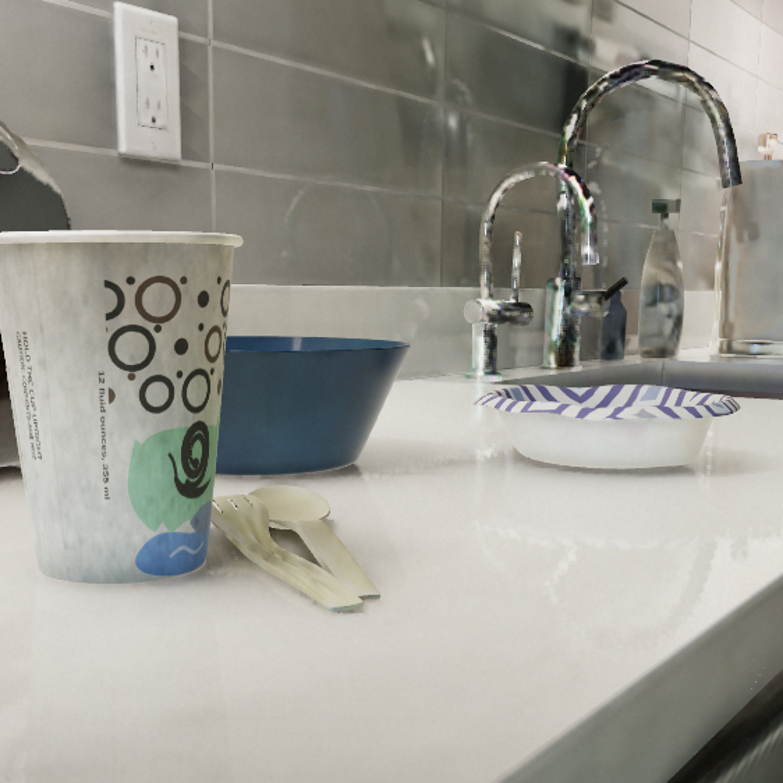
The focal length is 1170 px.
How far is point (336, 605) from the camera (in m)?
0.359
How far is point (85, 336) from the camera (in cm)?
36.8
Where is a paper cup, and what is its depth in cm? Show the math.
Pixel: (131, 484)
Edges: (110, 231), (110, 583)
Size in pixels = 583 - 231 = 352 px
Real size ≈ 11.4 cm
Depth = focal length * real size / size in pixels = 1170 * 11.4 / 352 = 37.9 cm
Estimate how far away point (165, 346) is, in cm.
37.5
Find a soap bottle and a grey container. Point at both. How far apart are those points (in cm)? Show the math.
Soap bottle: at (659, 277), depth ≈ 173.2 cm
Grey container: at (769, 265), depth ≈ 184.2 cm
Gap in the image plane ≈ 20.6 cm
Depth gap = 184.2 - 173.2 = 11.0 cm
Total distance = sqrt(gap in the image plane^2 + depth gap^2) = sqrt(20.6^2 + 11.0^2) = 23.4 cm
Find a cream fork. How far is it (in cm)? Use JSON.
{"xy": [282, 564], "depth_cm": 40.8}
